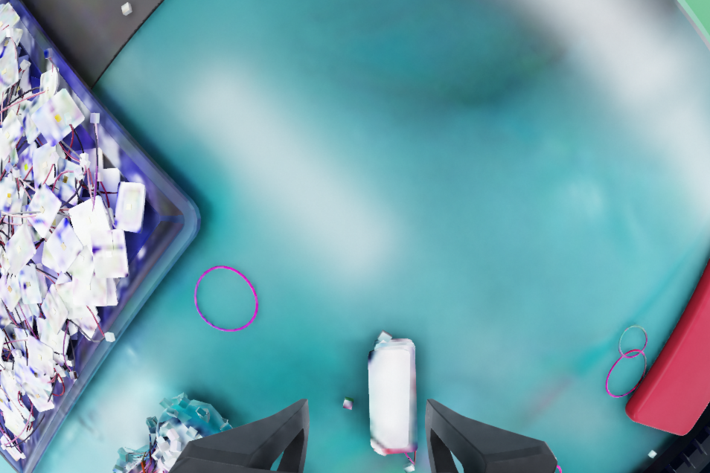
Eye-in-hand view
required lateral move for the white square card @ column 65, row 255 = Left.
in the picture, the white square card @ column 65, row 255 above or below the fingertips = Above.
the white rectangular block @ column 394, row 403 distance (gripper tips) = 0.023m.
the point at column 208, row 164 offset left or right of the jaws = Left: 0.074m.
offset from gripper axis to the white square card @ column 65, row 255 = Left: 0.157m; up: 0.061m.
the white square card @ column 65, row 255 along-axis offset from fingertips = 0.014m.
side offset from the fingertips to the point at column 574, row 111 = Right: 0.100m.
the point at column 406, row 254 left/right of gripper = Right.
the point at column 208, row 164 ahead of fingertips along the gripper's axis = 0.030m.
